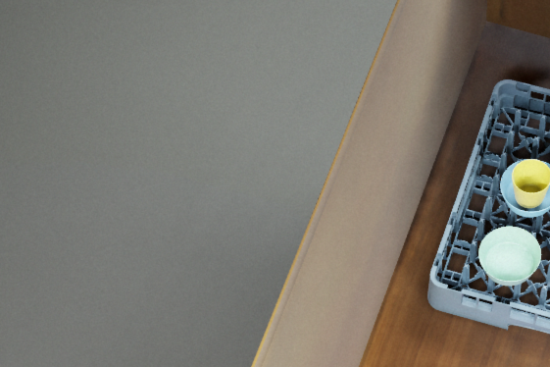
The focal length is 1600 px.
1. The green bowl at (520,253): how wide?
0.4 feet
